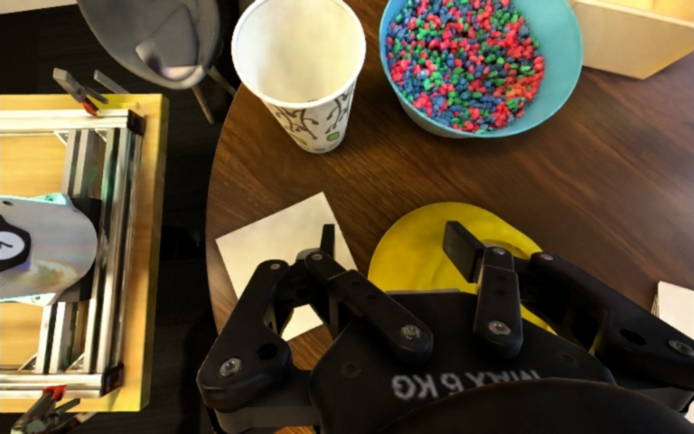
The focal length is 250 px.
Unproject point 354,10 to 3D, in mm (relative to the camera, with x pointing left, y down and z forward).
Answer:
(-9, -243, 296)

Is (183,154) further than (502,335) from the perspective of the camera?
Yes

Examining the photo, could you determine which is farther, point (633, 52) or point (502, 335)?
point (633, 52)

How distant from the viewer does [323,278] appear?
10.1 centimetres

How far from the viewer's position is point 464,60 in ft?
0.813

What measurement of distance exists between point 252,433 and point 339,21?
0.756 feet

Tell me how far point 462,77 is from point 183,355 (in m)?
1.583

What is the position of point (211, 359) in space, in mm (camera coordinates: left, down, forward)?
(37, 39, 69)

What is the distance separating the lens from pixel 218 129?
4.568ft

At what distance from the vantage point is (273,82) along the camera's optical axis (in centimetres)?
22.1

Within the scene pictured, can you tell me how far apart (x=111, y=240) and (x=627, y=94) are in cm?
77.1

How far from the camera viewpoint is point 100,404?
0.448m

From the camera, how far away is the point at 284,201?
0.877ft

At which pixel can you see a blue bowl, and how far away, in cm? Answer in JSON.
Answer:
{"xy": [565, 52], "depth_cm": 22.6}

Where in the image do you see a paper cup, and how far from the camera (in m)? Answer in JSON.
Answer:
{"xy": [304, 42], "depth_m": 0.208}

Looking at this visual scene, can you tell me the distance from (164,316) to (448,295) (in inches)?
62.52

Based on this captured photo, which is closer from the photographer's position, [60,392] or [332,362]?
[332,362]

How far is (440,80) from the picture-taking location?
0.785 ft

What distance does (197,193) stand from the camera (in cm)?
134.8
